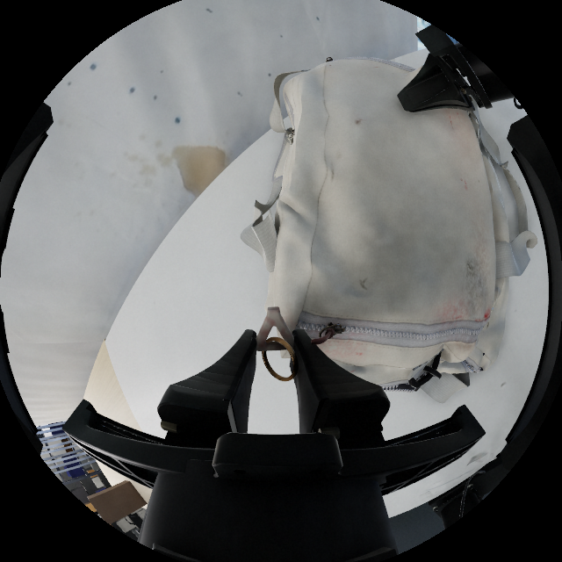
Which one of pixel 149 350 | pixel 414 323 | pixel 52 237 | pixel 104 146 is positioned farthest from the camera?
pixel 149 350

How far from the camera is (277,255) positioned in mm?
139

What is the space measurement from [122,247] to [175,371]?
295 mm

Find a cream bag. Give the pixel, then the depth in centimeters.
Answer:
(396,297), 12.3 centimeters

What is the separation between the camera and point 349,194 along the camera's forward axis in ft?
0.42

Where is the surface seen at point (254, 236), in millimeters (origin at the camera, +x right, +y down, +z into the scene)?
(-26, -44, 198)

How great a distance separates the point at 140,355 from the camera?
39.3cm

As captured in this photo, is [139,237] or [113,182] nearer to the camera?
[113,182]

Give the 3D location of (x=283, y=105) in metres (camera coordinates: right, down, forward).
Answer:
(0.005, -0.370, 0.323)

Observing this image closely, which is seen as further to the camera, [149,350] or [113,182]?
[149,350]

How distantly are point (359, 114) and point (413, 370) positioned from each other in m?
0.22

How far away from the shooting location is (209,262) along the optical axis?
13.14 inches

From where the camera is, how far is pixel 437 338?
123 millimetres

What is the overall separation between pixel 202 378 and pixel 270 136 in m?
0.41

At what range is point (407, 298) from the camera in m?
0.12

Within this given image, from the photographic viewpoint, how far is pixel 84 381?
24.69 inches

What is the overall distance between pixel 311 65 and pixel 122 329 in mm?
784

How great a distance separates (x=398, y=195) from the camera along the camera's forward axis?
0.13m
